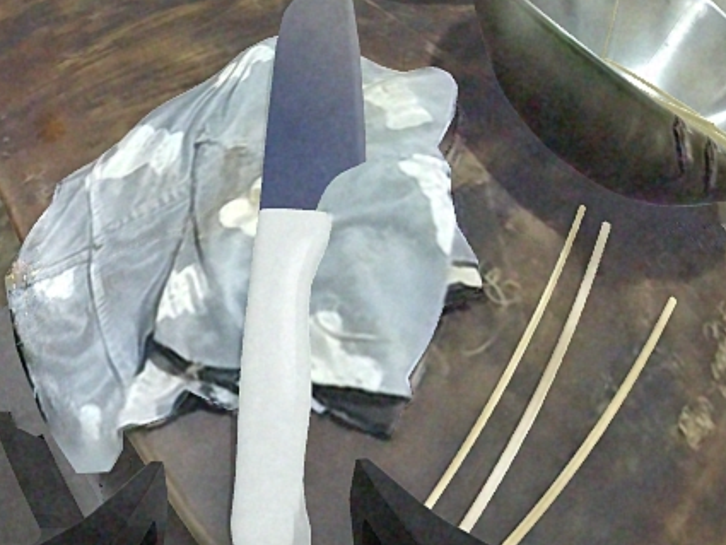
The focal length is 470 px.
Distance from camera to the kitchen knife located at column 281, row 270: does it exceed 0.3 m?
Nope

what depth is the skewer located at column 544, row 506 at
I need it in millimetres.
Around 161 mm

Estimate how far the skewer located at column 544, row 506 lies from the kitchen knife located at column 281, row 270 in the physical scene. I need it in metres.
Around 0.136 m

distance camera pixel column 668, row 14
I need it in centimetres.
Around 28.3 cm

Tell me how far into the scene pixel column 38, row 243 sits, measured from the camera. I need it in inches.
Around 6.9 in

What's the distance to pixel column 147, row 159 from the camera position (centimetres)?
Around 19.1 cm

